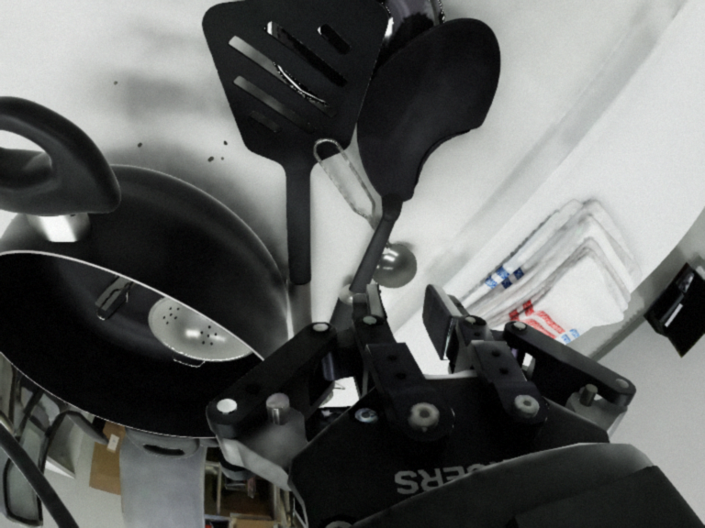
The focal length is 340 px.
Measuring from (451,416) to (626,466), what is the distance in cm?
4.1

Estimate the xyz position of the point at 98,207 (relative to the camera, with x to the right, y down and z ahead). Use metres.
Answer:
(-0.094, -0.021, 0.102)

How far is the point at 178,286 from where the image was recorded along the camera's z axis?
0.138 meters

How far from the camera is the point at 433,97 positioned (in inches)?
7.10

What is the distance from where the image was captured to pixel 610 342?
0.880m

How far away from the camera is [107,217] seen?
0.135 meters

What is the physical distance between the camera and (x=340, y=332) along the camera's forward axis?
0.126m

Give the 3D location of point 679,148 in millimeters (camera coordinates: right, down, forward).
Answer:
(320, -113, 212)

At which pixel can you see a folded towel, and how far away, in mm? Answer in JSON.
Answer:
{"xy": [552, 297], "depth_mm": 254}

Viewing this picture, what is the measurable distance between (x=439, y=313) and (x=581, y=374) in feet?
0.224

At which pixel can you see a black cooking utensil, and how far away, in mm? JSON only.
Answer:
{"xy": [439, 97], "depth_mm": 180}

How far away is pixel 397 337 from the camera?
12.53 inches

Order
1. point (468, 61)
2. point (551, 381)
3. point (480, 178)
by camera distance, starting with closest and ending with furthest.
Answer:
1. point (551, 381)
2. point (468, 61)
3. point (480, 178)

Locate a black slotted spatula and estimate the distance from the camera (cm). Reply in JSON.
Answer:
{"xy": [270, 144], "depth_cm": 19.2}

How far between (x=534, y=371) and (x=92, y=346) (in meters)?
0.378

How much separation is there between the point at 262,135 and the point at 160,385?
0.279 metres

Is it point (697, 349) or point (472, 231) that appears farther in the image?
point (697, 349)

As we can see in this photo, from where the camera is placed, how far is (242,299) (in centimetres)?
17.4

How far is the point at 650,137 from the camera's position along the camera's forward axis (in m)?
0.207

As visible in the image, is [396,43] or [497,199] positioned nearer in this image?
[396,43]
